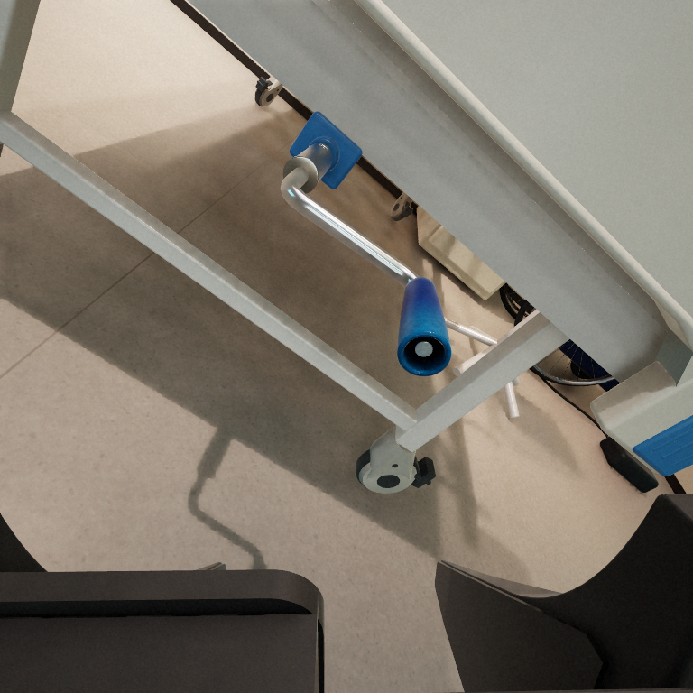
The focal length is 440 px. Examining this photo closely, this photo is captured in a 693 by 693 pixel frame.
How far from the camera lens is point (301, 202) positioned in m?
0.254

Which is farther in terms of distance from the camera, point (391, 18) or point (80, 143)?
point (80, 143)

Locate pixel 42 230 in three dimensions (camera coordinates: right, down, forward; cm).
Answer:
(-47.1, -18.0, 67.6)

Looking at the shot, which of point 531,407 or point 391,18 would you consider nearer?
point 391,18

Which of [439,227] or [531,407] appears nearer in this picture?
[531,407]

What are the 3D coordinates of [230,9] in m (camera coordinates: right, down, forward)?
(-0.092, -0.266, 0.344)

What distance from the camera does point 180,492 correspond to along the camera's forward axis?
54.9 centimetres

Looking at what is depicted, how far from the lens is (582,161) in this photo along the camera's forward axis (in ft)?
1.046

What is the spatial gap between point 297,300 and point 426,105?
0.699m

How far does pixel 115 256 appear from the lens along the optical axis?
0.741 m

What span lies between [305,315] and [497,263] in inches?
24.73

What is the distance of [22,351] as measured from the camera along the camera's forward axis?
535 mm

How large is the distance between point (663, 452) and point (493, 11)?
432mm

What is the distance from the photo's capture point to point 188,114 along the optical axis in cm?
132.3

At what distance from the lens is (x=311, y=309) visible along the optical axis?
1047mm

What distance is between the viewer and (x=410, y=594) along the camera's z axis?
0.678 m

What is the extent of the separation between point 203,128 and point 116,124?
356 mm

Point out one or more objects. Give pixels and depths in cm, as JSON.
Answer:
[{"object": "blue handled bed crank", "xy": [421, 317], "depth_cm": 20.7}]
